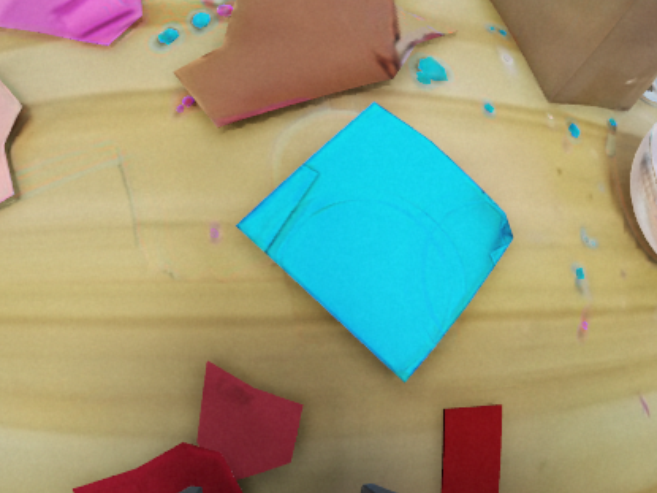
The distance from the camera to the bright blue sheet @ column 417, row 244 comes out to 0.180 m.
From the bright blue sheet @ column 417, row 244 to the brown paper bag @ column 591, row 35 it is 0.153 m.
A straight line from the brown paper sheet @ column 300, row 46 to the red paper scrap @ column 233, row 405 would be 0.170 m long.
